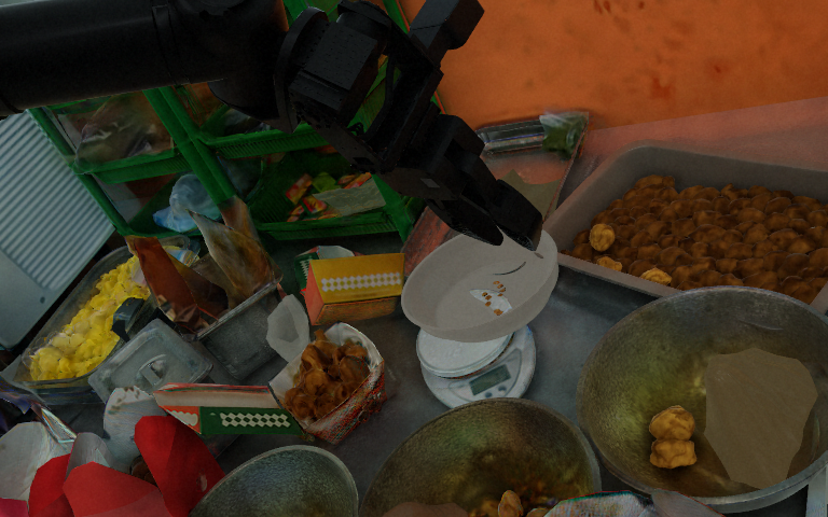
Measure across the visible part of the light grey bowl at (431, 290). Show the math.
Actual size: about 16.5 cm
Edge pixels: (401, 302), (558, 270)
Size in pixels = sqrt((558 - 401)^2 + (302 - 270)^2) = 160 px
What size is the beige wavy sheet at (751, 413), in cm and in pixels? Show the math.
Actual size: about 10.2 cm
Edge pixels: (730, 480), (770, 353)
Size in pixels = sqrt((770 - 730)^2 + (480 - 353)^2) = 133 px
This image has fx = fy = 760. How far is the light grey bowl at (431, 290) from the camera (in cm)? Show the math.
Depth = focal length * actual size / size in pixels = 760 * 16.5 / 160 = 78.4 cm
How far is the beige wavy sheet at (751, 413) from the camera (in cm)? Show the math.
Depth = focal length * actual size / size in pixels = 760 * 10.2 / 133 = 58.3 cm
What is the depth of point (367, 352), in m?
0.828
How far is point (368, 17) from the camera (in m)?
0.559
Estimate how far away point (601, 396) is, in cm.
62.7
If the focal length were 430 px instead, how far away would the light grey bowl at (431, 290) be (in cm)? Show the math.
Depth = focal length * actual size / size in pixels = 430 * 16.5 / 160 = 44.3 cm
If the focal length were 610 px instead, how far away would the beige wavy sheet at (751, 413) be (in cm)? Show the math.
Depth = focal length * actual size / size in pixels = 610 * 10.2 / 133 = 46.8 cm
